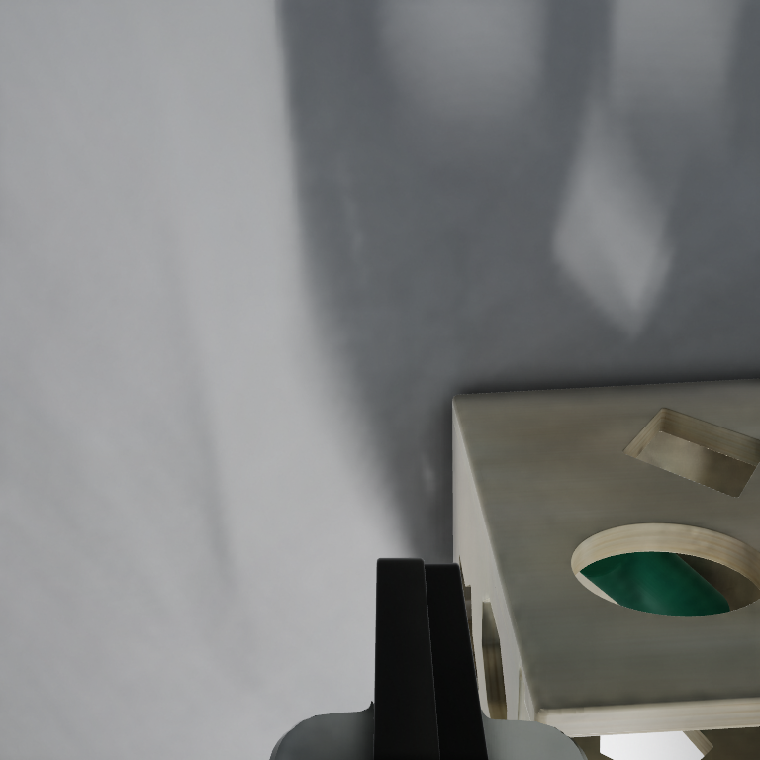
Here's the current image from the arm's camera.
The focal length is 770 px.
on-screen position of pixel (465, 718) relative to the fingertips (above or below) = below
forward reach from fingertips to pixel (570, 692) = 0.018 m
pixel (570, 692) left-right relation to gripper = right
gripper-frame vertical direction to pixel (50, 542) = down
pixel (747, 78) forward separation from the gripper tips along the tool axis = 0.159 m
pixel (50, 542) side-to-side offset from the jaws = left: 0.134 m
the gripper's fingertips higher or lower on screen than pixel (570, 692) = higher
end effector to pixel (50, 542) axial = 0.150 m
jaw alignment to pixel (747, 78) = right: 0.107 m, then up: 0.066 m
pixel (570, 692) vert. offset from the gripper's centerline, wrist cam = down: 0.038 m
